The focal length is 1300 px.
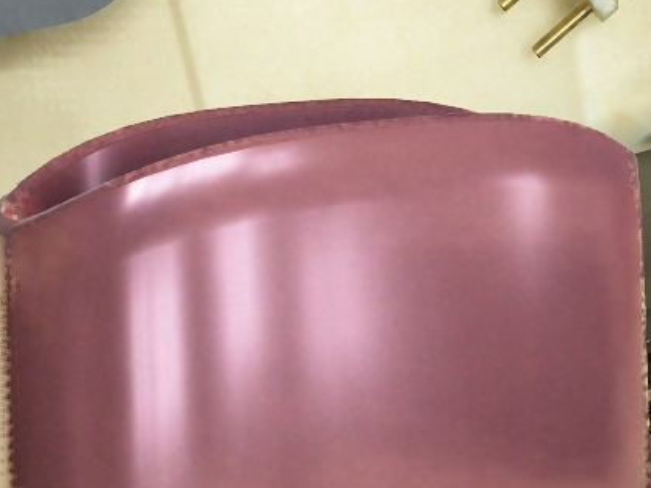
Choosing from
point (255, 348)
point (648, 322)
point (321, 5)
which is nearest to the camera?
point (255, 348)

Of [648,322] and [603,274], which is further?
[648,322]

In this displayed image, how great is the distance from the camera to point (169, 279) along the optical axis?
0.202 feet

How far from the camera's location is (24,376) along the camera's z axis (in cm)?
6.3

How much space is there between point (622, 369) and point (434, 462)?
0.014 meters

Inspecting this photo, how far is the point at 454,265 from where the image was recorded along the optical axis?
0.220 feet

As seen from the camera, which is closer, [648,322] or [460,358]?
[460,358]

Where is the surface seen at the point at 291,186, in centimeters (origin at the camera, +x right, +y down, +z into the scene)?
(-0.2, -0.3, 6.3)

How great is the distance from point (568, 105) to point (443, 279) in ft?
1.175

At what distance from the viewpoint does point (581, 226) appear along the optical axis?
2.80 inches

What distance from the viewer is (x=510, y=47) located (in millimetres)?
401

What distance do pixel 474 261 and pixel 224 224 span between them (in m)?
0.014

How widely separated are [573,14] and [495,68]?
2.8 cm

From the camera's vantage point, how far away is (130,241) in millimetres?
61

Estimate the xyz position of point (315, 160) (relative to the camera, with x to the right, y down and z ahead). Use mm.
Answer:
(0, -4, 63)

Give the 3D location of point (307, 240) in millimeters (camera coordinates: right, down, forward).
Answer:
(-1, 0, 63)

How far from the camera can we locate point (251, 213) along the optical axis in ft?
0.204

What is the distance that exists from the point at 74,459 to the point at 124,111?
30.6 cm

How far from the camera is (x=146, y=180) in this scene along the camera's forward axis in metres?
0.061

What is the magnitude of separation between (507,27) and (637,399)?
13.10 inches

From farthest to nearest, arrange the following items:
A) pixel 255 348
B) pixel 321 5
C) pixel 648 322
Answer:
pixel 321 5 → pixel 648 322 → pixel 255 348

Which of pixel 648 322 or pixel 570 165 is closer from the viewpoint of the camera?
pixel 570 165

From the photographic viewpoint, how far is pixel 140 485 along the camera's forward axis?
2.47 inches
